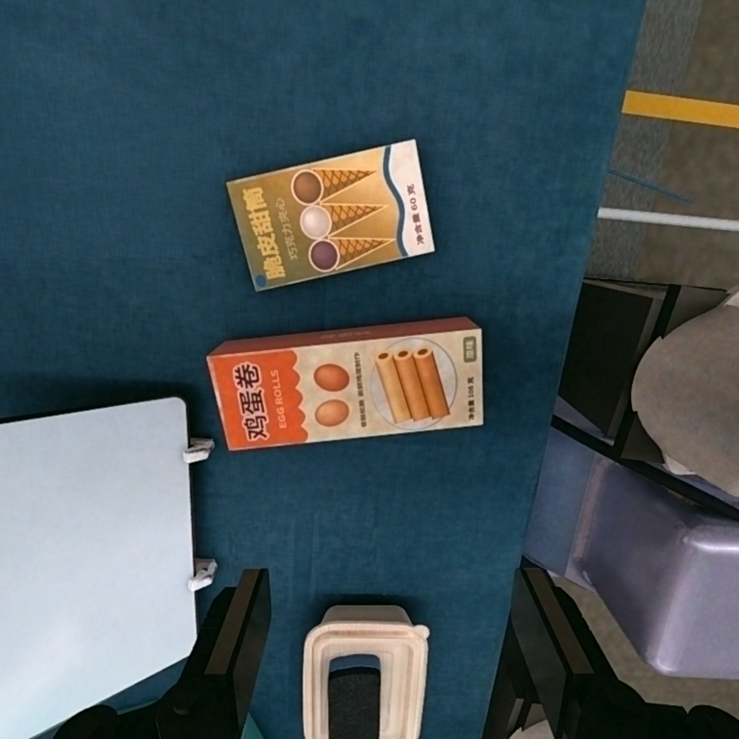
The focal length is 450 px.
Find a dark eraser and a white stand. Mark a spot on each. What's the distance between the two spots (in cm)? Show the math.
Dark eraser: pixel (344, 714), depth ≈ 46.0 cm
White stand: pixel (200, 576), depth ≈ 45.4 cm
Difference across the image ≈ 20.4 cm
Depth difference = 46.0 − 45.4 = 0.6 cm
Straight-line distance = √(difference across the image² + depth difference²) = √(20.4² + 0.6²) = 20.4 cm
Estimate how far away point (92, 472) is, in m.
0.366
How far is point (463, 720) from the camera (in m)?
0.563
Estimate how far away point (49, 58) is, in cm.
34.9
